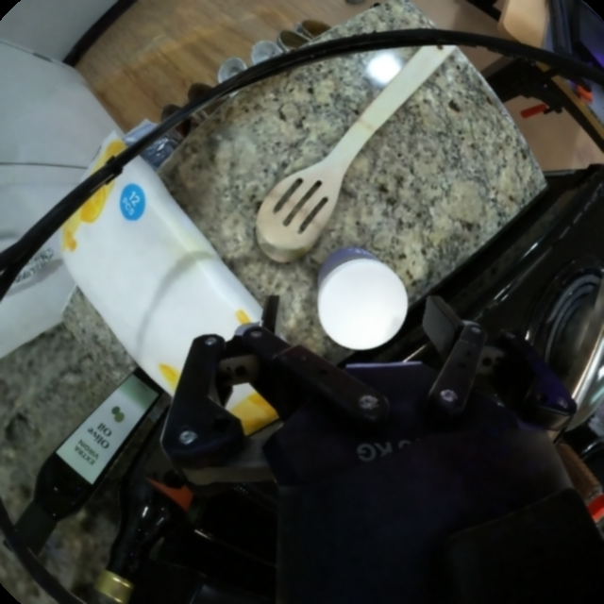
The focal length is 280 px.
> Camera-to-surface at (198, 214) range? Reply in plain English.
I'd say 10.2 in.
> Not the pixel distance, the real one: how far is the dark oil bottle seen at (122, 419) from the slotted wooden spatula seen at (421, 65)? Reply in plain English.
Straight line: 18.4 in.
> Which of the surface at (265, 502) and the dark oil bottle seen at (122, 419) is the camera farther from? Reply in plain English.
I think the surface at (265, 502).
